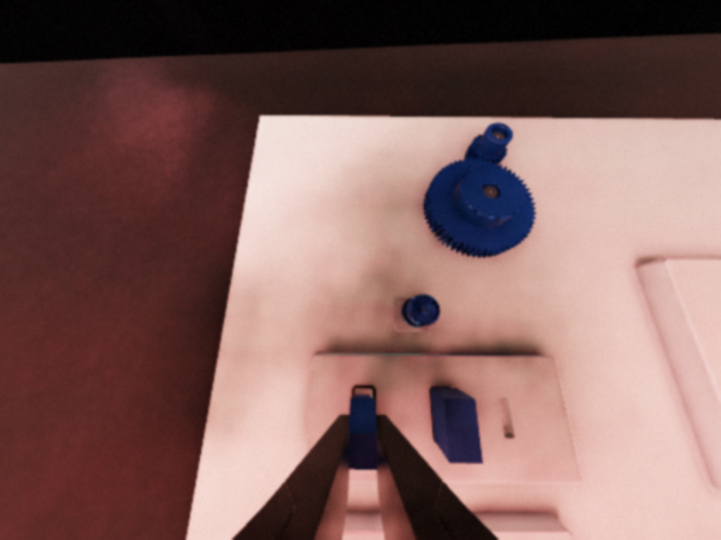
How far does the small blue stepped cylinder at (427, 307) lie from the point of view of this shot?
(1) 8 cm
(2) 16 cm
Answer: (1)
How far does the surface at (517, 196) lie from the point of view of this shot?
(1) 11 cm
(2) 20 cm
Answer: (1)
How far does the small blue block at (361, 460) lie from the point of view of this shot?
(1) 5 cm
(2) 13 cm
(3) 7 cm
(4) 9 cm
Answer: (3)
